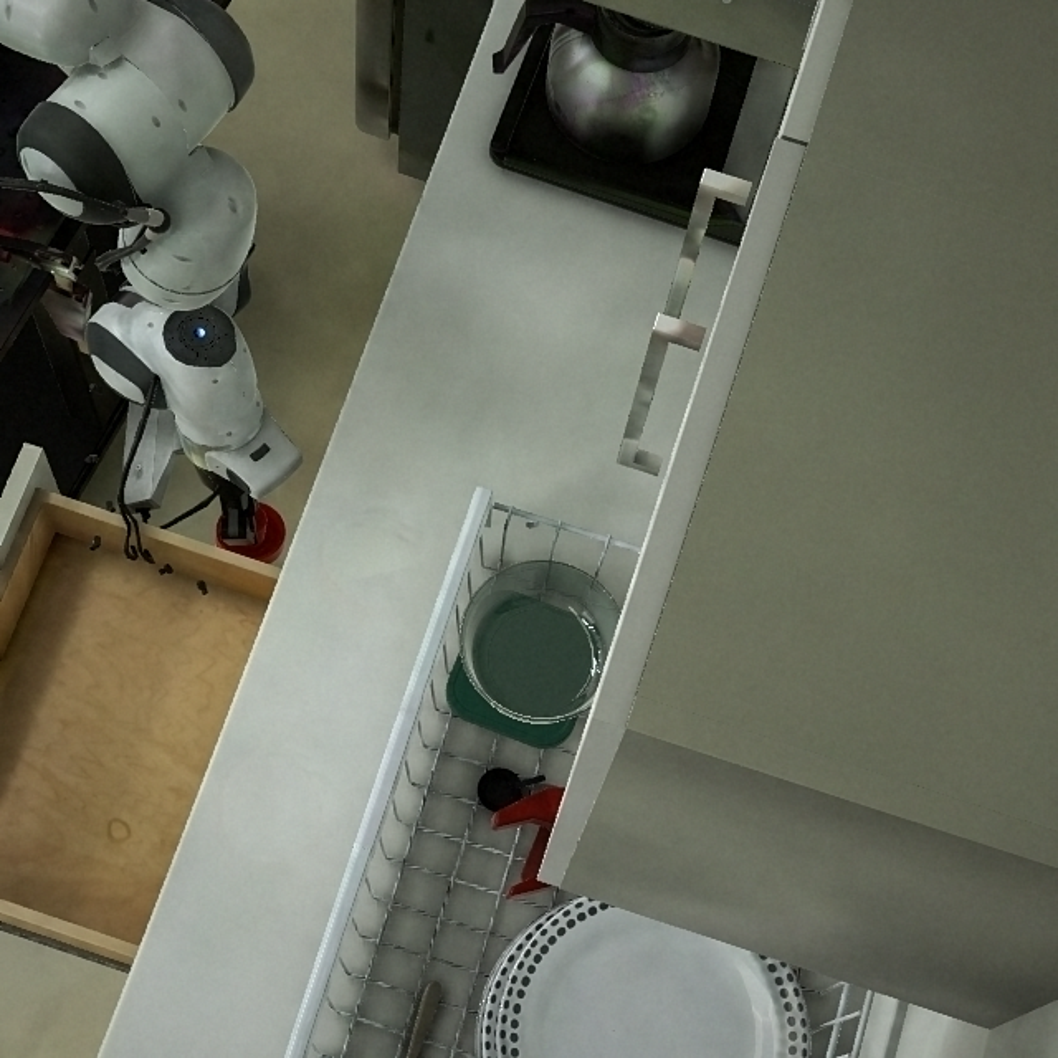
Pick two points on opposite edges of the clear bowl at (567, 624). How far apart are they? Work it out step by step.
Physical span ≈ 15.0 cm
Edges: (509, 717), (558, 562)
Apparent span = √((558 - 509)² + (717 - 562)²) = 163 px
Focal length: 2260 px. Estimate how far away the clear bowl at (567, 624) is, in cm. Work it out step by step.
Depth = focal length × physical span / apparent span = 2260 × 15.0 / 163 = 208.0 cm
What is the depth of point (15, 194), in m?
2.225
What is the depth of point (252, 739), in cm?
203.8
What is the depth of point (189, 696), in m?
2.213
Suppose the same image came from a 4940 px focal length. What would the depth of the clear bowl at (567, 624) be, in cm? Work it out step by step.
Depth = focal length × physical span / apparent span = 4940 × 15.0 / 163 = 454.6 cm
